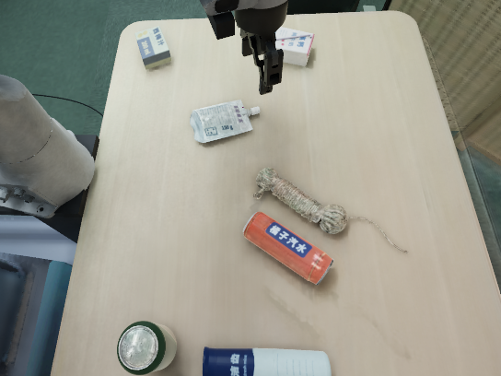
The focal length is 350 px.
<question>In this image, is the orange red drink can located at (284, 240) narrower than 30 millimeters?</question>
<answer>No</answer>
<question>What's the biggest dimension of the orange red drink can located at (284, 240) (millimetres)? Number only.</question>
<answer>144</answer>
<question>whats closer to the camera the silvery drink pouch located at (212, 130) or the green drink can located at (147, 350)</question>
<answer>green drink can</answer>
<question>What's the overall length of the silvery drink pouch located at (212, 130) (millimetres)? Number only.</question>
<answer>126</answer>
